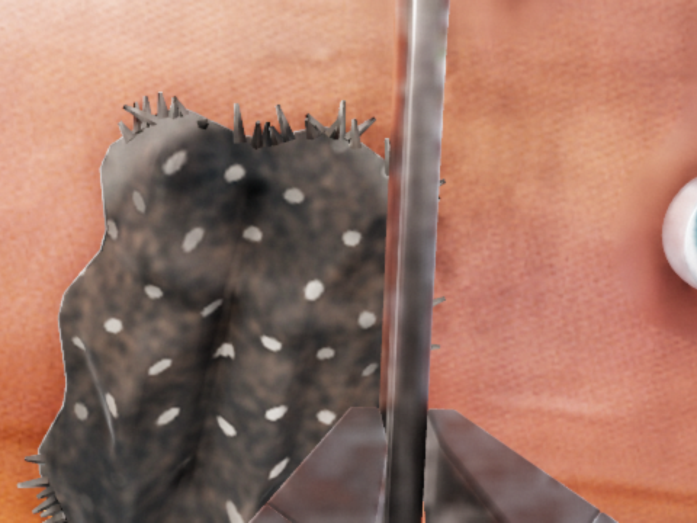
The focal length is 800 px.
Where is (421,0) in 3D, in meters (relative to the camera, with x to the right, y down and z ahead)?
(0.009, -0.031, 0.096)

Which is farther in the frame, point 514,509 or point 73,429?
point 73,429

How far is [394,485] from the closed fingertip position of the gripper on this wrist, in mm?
8

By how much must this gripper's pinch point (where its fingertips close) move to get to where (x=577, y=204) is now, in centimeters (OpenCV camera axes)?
(4.0, -3.7, 4.8)

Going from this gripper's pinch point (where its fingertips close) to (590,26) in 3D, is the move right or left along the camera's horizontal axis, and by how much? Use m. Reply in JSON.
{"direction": "right", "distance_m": 0.041}

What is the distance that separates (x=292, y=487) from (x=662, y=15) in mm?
122

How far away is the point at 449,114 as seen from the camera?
0.515 ft

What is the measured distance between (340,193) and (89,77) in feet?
0.178

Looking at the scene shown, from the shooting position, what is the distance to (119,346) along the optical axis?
146 millimetres

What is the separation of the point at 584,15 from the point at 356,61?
45 mm

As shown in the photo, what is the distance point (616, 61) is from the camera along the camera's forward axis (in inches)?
6.17

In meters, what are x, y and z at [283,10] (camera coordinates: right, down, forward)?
(-0.012, -0.048, 0.153)

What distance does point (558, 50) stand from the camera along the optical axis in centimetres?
15.6

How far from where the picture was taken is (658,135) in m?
0.159

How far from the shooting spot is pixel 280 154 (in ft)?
0.491

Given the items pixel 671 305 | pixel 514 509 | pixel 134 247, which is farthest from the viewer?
pixel 671 305

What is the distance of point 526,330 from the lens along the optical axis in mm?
164

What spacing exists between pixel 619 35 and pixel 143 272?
0.331ft

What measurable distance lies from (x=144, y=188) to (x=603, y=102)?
0.089 meters

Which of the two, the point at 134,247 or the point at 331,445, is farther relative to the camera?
the point at 134,247

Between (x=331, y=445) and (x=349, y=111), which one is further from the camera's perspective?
(x=349, y=111)

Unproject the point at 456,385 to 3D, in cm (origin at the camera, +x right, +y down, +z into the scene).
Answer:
(2.2, 2.6, 16.5)

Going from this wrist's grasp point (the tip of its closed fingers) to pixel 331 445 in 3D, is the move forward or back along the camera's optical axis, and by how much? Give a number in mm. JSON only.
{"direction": "back", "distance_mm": 19}

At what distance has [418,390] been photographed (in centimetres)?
10.3

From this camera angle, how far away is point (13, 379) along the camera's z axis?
162 mm

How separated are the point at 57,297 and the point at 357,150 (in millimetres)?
67

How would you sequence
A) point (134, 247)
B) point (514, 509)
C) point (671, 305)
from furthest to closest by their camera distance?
point (671, 305) → point (134, 247) → point (514, 509)
